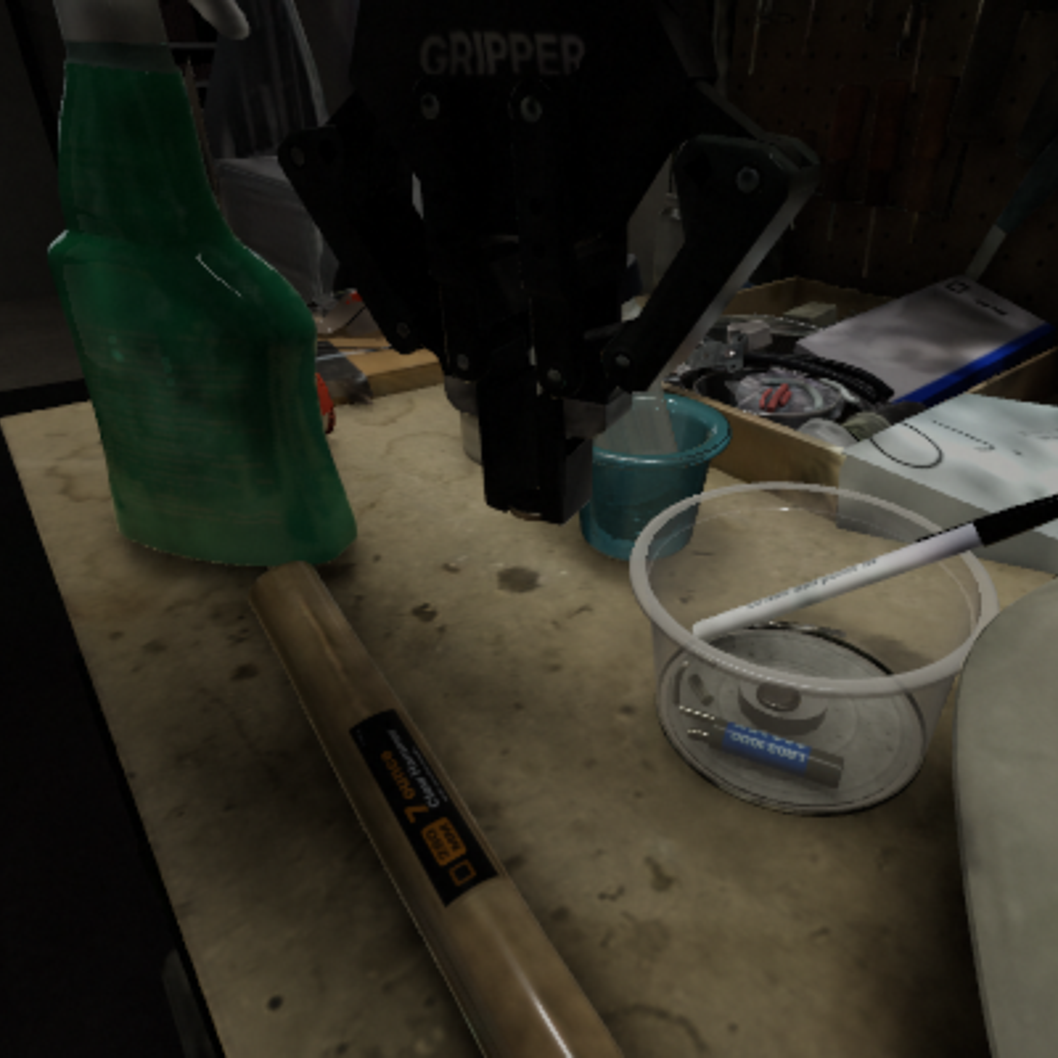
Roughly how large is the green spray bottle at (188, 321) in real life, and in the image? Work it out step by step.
Actual size ≈ 20.5 cm
Edge pixels: (115, 42), (253, 565)
Size in the image = √((253 - 115)² + (565 - 42)²) = 541 px
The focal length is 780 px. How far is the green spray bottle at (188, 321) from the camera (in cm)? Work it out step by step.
Depth = focal length · actual size / size in the image = 780 · 20.5 / 541 = 29.6 cm
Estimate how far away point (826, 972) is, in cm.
20.6
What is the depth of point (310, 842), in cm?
23.7
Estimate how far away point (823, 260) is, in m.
0.70
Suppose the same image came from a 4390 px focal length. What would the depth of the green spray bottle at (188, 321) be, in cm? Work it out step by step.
Depth = focal length · actual size / size in the image = 4390 · 20.5 / 541 = 166.3 cm
